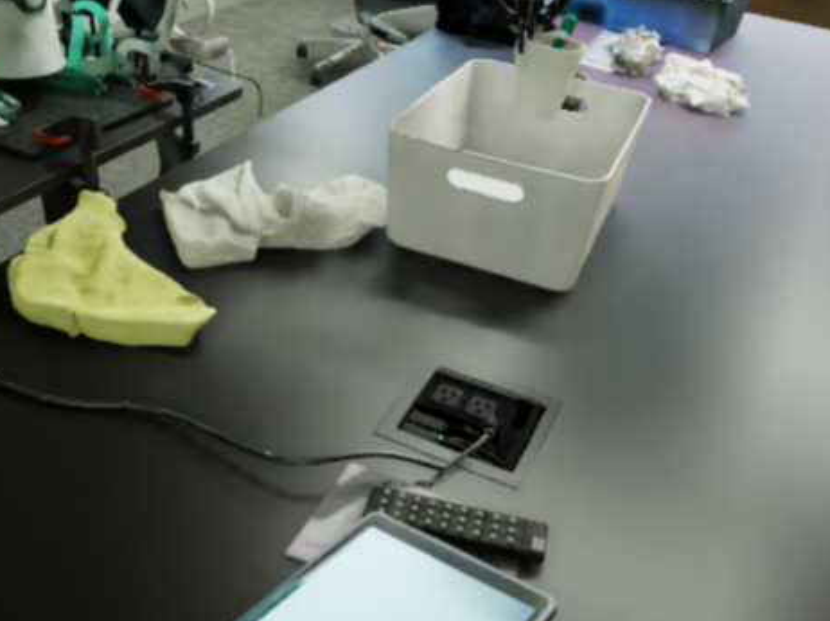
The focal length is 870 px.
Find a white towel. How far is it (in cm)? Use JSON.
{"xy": [207, 236], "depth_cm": 112.5}
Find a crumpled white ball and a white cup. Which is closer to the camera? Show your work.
Crumpled white ball: pixel (638, 60), depth: about 191.3 cm
White cup: pixel (538, 60), depth: about 119.6 cm
Depths: 119.6 < 191.3
Answer: white cup
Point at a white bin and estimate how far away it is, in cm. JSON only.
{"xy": [493, 191], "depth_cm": 136.4}
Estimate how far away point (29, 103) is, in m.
1.298
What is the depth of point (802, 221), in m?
1.413
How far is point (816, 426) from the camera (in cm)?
97.8
